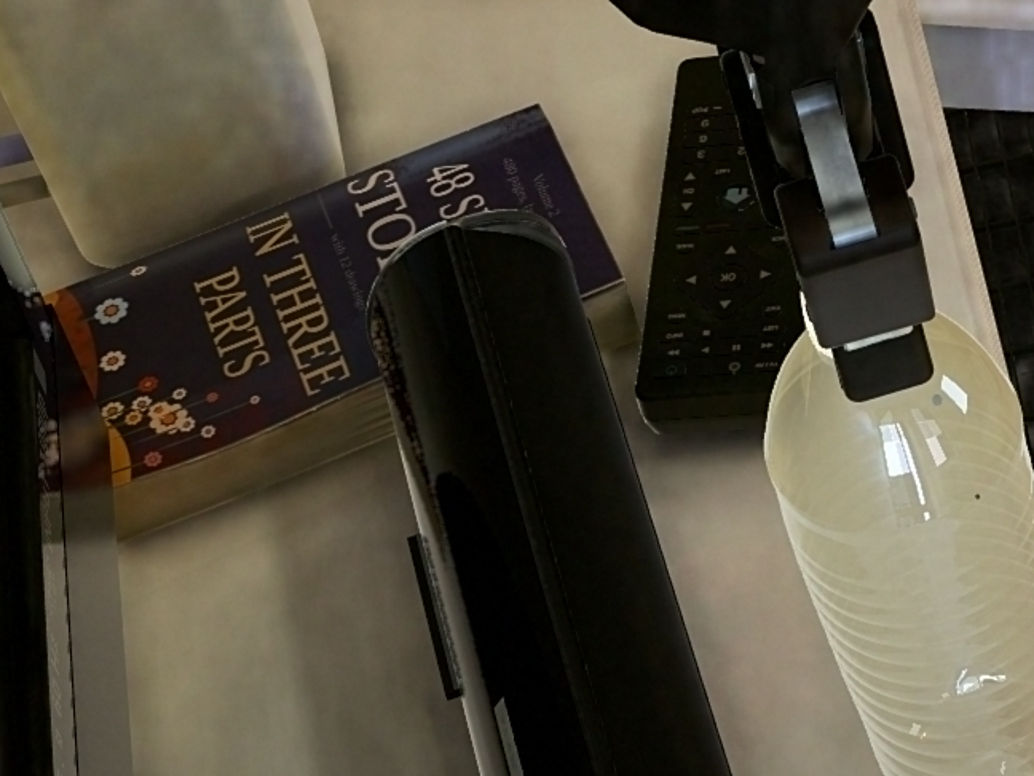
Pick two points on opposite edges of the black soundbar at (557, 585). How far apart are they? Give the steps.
True size ~ 7.3 cm
Edges: (429, 626), (662, 553)
Size in pixels = sqrt((662 - 429)**2 + (626 - 553)**2) = 244 px
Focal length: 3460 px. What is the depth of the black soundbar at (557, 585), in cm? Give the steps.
Depth = focal length * true size / size in pixels = 3460 * 7.3 / 244 = 103.5 cm
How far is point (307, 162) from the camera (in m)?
1.209
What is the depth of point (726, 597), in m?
1.078
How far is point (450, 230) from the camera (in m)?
1.084
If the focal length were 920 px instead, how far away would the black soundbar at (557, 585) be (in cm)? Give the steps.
Depth = focal length * true size / size in pixels = 920 * 7.3 / 244 = 27.5 cm
